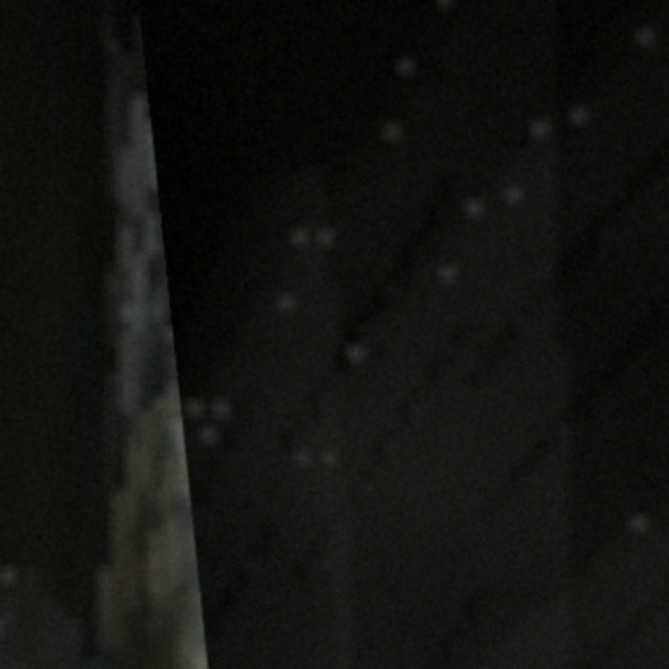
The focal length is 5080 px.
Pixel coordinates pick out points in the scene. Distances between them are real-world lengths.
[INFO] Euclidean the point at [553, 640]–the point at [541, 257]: 0.25 m
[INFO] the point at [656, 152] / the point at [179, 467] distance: 0.30 m
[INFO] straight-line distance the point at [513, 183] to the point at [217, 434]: 0.22 m
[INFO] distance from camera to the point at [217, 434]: 2.39 m
